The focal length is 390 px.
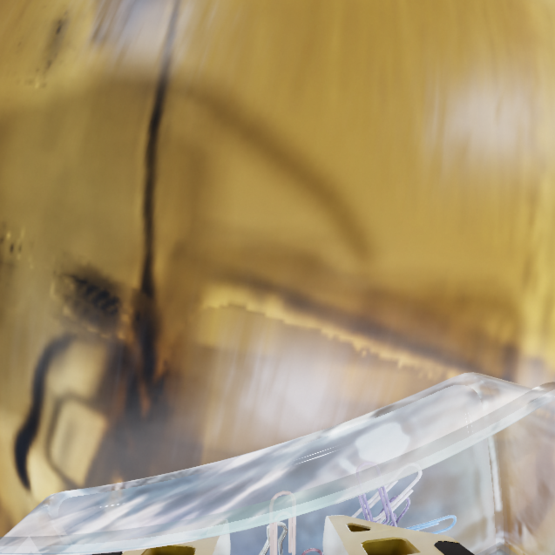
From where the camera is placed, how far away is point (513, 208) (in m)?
0.103

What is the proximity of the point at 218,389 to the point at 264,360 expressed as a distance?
0.047ft

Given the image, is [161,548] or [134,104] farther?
[134,104]

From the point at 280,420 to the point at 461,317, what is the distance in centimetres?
5.8

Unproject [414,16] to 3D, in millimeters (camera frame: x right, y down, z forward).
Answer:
(44, -82, 100)

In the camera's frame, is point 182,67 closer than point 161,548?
No

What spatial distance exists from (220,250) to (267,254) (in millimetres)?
12

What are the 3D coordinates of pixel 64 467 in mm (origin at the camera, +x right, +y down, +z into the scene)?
(-63, 57, 96)

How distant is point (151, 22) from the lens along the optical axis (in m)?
0.094

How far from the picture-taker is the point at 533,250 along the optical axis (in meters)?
0.104

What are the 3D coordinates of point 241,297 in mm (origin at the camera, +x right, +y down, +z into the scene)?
(-9, 5, 98)

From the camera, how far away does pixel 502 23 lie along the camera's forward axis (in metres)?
0.102

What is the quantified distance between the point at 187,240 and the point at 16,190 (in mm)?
54

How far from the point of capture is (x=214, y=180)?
0.318 ft

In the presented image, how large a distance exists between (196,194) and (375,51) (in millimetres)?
67

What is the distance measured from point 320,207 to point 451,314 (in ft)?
0.156

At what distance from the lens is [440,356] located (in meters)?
0.102

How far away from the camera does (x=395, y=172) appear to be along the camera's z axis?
10.0 centimetres

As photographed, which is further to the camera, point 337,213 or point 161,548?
point 337,213

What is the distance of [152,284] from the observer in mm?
97

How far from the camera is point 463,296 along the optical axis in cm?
10.3
